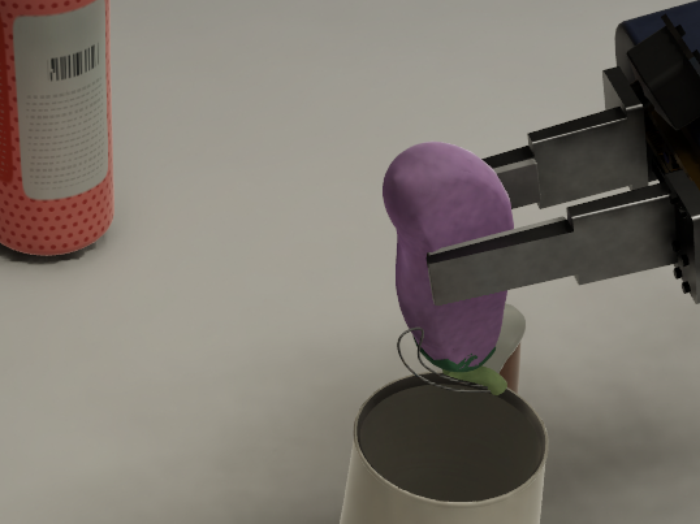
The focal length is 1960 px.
What's the camera's distance to the spot at pixel x=443, y=64?
1: 108cm
2: 207cm
1: 108cm
Which object lies further away from the lens, the purple toy eggplant at x=428, y=202 or the red bottle at x=26, y=64?
1: the red bottle
2: the purple toy eggplant
1: the red bottle
Ranking the spot at pixel x=177, y=402 and the spot at pixel x=335, y=1 by distance from the camera, which comes out farther?
1: the spot at pixel x=335, y=1
2: the spot at pixel x=177, y=402
1: the spot at pixel x=335, y=1
Depth estimate for the spot at pixel x=621, y=86, please.
1: 69cm
2: 148cm
1: 69cm
How far is the red bottle at x=26, y=64 located from the purple toy eggplant at x=428, y=202?
1: 28cm
2: 15cm
3: 103cm
4: 54cm
1: 28cm
The spot at pixel x=567, y=259 and the spot at pixel x=608, y=420: which one is nearer to the camera?
1: the spot at pixel x=608, y=420
2: the spot at pixel x=567, y=259
2: the spot at pixel x=567, y=259
Give me the depth of the spot at pixel x=603, y=53.
1: 229cm
2: 53cm
3: 110cm
3: 110cm
